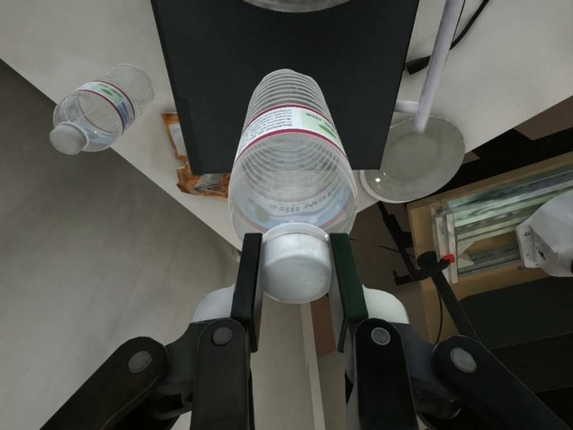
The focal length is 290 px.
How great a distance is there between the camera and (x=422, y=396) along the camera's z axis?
0.08 m

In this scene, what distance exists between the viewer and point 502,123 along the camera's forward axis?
0.50 meters

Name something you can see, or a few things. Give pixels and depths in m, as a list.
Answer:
- water bottle [99,109]: 0.313 m

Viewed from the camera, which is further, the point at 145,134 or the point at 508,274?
the point at 508,274

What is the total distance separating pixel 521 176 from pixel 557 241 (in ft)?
0.49

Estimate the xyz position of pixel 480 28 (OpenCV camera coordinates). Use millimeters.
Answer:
(273, -261, 414)

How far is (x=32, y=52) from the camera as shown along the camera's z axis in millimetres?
412

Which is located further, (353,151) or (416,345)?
(353,151)

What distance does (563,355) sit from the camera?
97.3 centimetres

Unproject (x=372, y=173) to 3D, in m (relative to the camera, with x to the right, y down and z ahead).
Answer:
(0.159, -0.077, 0.543)

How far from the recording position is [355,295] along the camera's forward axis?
0.284 ft

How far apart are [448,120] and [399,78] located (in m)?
0.30

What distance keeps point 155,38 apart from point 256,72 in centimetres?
25.2

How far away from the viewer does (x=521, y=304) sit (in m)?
0.81

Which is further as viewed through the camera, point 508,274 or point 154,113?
point 508,274

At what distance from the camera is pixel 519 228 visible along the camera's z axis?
634mm

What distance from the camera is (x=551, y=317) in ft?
2.48

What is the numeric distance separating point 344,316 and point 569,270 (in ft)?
2.43
